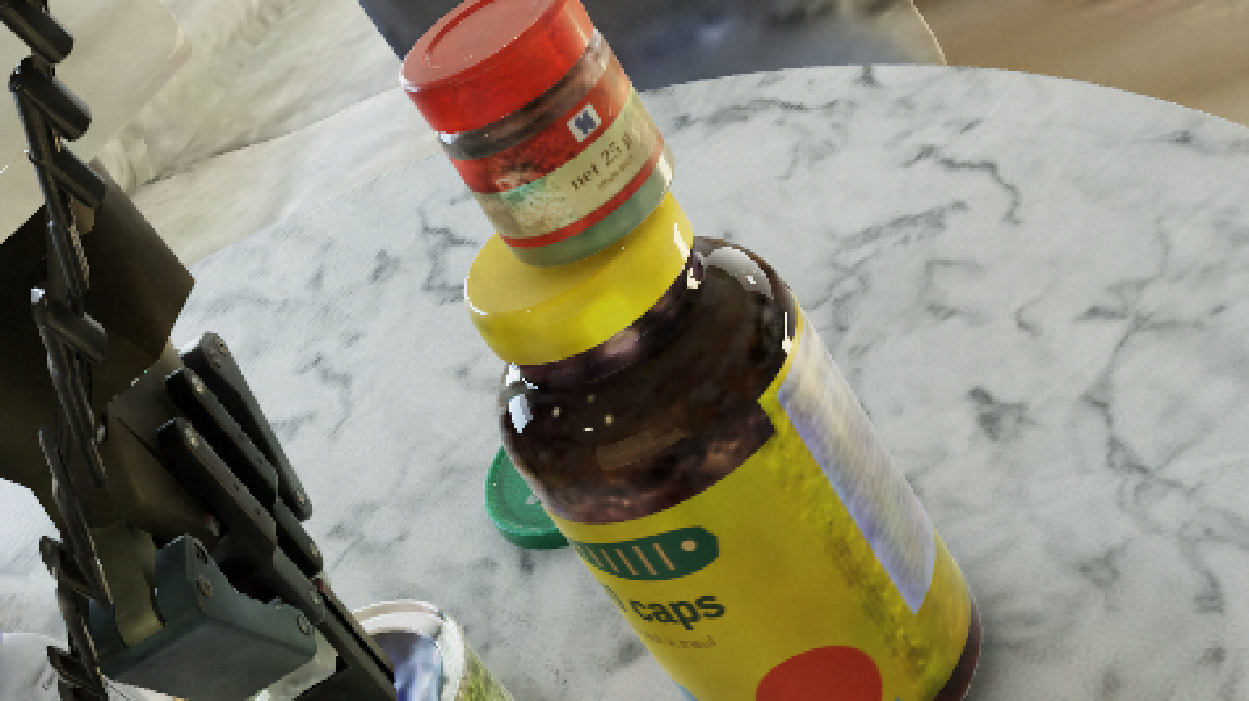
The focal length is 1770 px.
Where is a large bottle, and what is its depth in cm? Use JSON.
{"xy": [736, 455], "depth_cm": 40.3}
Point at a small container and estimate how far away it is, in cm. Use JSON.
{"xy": [549, 200], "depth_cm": 39.1}
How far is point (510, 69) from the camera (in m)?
0.377
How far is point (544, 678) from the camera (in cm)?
55.0
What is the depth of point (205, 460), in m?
0.423
